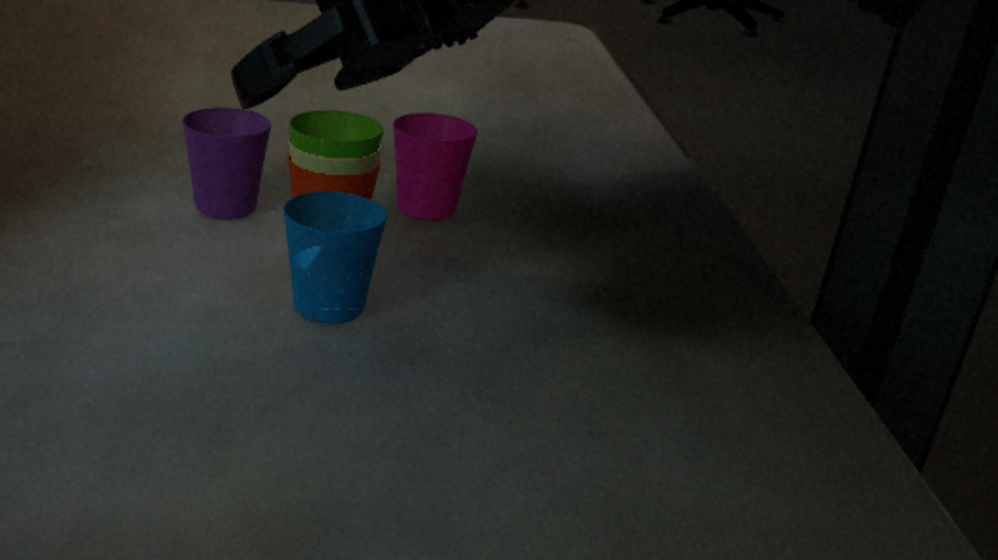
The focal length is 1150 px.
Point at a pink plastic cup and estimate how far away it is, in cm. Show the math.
Position in the image: (421, 177)
Edge pixels: (435, 112), (435, 219)
Apparent size = 219 − 112 = 107 px
True size ≈ 10.8 cm
Distance from the camera = focal length × true size ÷ apparent size = 1150 × 10.8 ÷ 107 = 116.1 cm
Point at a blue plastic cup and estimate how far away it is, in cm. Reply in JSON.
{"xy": [326, 237], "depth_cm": 84.5}
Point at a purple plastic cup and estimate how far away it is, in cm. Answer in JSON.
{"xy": [224, 149], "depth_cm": 100.5}
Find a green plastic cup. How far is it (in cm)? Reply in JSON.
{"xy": [333, 136], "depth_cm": 100.2}
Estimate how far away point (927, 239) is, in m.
1.060
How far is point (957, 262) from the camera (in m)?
1.069
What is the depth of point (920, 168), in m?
1.047
